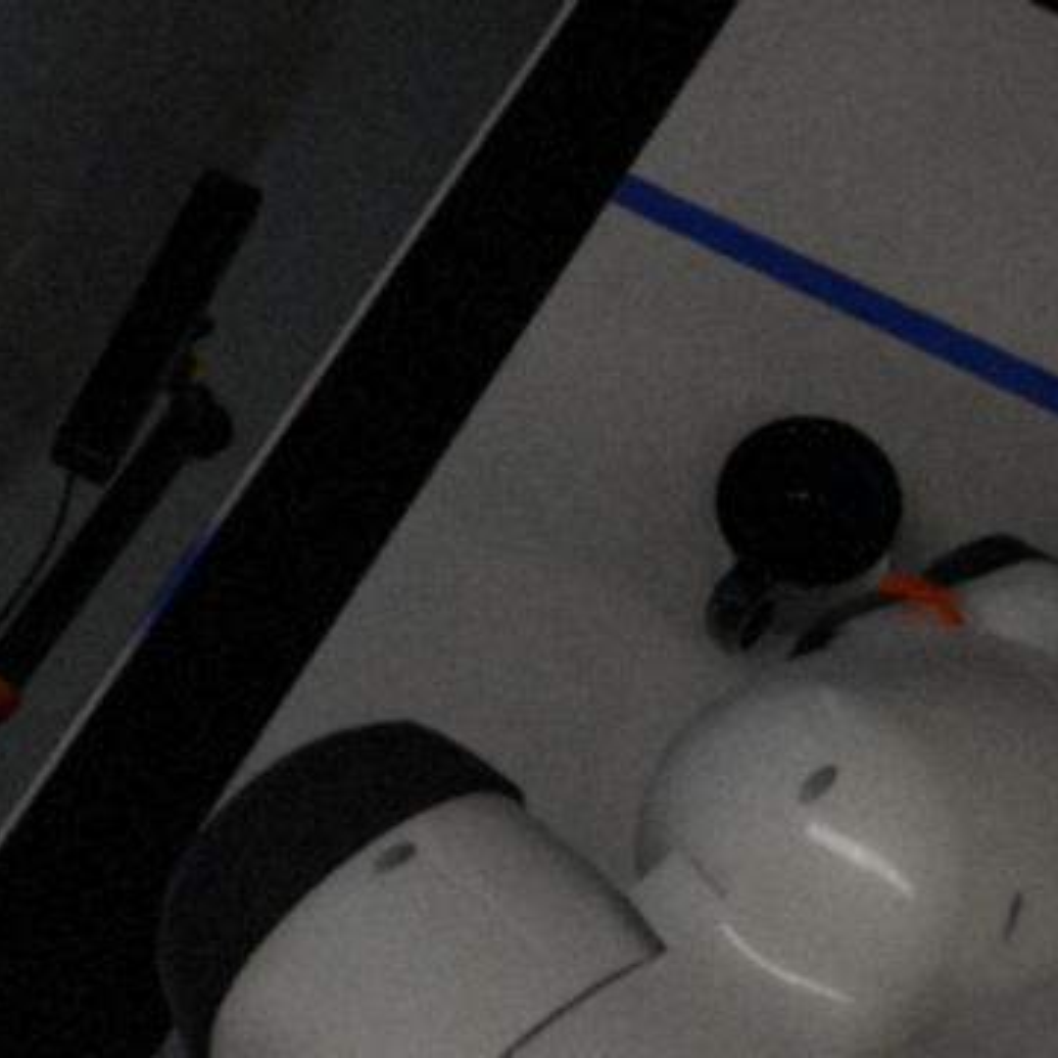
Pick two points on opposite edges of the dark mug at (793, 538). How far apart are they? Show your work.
Actual span ≈ 9.3 cm
Edges: (720, 531), (890, 548)
Span in the image = √((890 − 720)² + (548 − 531)²) = 171 px
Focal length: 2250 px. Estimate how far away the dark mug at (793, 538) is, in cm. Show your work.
Depth = focal length × actual span / span in the image = 2250 × 9.3 / 171 = 122.4 cm
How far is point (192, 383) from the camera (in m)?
1.184
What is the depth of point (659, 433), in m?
1.358
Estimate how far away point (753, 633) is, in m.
1.285
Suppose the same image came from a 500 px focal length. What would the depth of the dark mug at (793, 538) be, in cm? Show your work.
Depth = focal length × actual span / span in the image = 500 × 9.3 / 171 = 27.2 cm
